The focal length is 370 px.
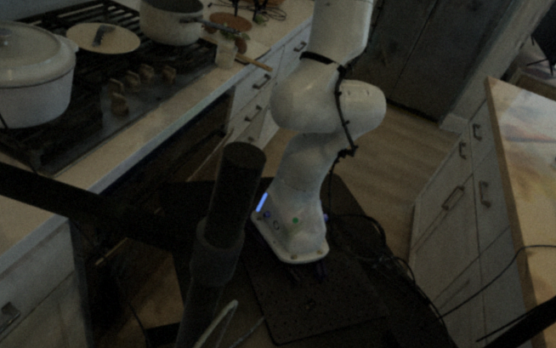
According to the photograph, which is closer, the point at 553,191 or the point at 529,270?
the point at 529,270

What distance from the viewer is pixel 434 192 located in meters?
2.149

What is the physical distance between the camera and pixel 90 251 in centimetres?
87.2

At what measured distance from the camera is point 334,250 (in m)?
0.994

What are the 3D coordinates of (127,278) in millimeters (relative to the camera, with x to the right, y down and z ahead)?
(-472, 329, 1155)

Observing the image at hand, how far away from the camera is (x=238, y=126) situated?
163.4 centimetres

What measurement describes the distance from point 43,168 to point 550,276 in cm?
115.6

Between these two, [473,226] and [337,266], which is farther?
[473,226]

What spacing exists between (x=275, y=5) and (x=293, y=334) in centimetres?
160.3

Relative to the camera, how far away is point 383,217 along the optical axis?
2.390 meters

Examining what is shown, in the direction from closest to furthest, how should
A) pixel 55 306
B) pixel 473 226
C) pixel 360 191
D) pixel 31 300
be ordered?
1. pixel 31 300
2. pixel 55 306
3. pixel 473 226
4. pixel 360 191

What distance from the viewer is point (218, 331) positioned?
2.470 ft

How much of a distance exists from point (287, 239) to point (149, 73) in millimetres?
615

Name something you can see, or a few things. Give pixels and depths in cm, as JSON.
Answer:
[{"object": "hob grate", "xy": [118, 6], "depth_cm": 134.1}, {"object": "white saucepan", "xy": [161, 19], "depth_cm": 112.7}]

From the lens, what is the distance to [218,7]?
1716 millimetres

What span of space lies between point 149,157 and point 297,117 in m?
0.467

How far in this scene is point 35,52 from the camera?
72.5 centimetres

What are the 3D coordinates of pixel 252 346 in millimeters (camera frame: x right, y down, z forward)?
(-51, 349, 751)
